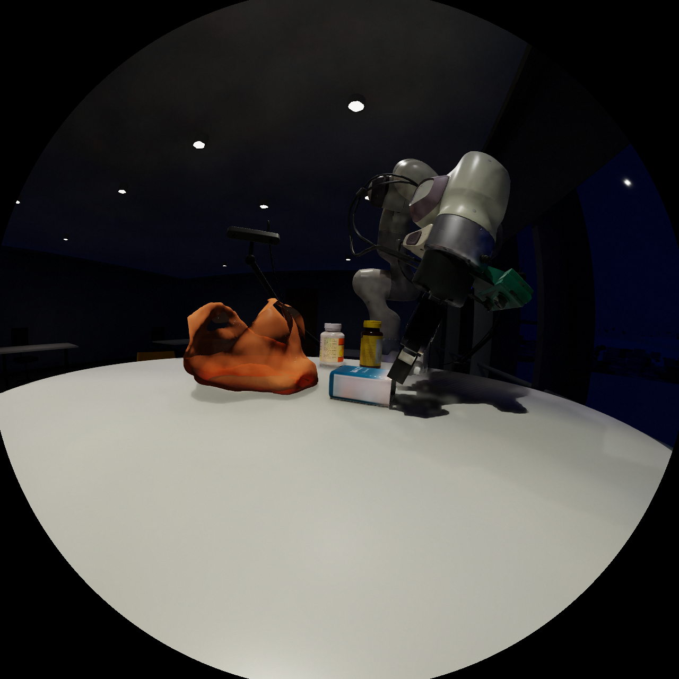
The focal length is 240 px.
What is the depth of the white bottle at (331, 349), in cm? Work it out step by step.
Physical size ≈ 7.9 cm
Endpoints: (331, 366), (332, 331)
Size in pixels = √((332 − 331)² + (366 − 331)²) = 35 px
Depth = focal length × physical size / size in pixels = 240 × 7.9 / 35 = 54.2 cm
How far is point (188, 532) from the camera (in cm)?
7.6
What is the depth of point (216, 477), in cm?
12.9
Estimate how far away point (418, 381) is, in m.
0.430
